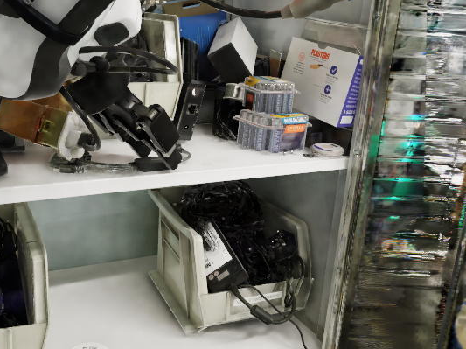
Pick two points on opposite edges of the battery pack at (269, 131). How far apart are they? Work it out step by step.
Physical span ≈ 9.7 cm
Opposite edges: (237, 130), (305, 133)
Span in the image = √((305 − 237)² + (133 − 130)²) = 68 px
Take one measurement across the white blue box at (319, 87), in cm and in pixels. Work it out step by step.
Physical span ≈ 9.9 cm
Opposite edges: (312, 116), (331, 47)
Span in the image = √((331 − 312)² + (116 − 47)²) = 72 px
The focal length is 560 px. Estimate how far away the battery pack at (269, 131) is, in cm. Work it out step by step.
Depth = focal length × physical span ÷ span in the image = 560 × 9.7 ÷ 68 = 79.9 cm
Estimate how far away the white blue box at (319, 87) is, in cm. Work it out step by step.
Depth = focal length × physical span ÷ span in the image = 560 × 9.9 ÷ 72 = 77.0 cm
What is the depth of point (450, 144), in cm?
75.8
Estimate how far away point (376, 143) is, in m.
0.740
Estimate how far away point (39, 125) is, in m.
0.530
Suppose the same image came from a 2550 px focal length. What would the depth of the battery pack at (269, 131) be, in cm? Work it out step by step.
Depth = focal length × physical span ÷ span in the image = 2550 × 9.7 ÷ 68 = 363.8 cm
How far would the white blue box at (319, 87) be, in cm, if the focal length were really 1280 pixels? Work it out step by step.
Depth = focal length × physical span ÷ span in the image = 1280 × 9.9 ÷ 72 = 176.0 cm
